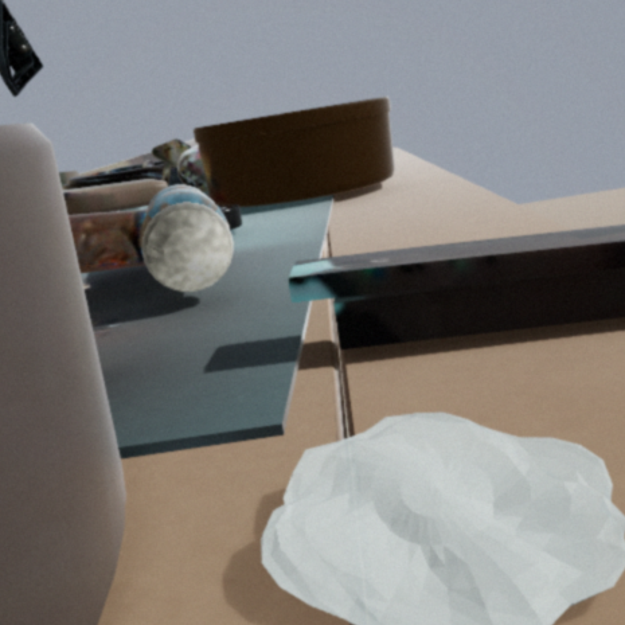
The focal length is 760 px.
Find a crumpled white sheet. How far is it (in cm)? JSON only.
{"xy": [355, 545], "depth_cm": 8.3}
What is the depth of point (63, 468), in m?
0.08
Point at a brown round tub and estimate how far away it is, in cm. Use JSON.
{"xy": [280, 156], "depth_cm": 40.1}
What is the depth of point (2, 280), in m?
0.07
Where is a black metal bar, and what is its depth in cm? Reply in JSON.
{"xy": [379, 315], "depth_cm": 15.7}
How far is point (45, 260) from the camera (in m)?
0.08
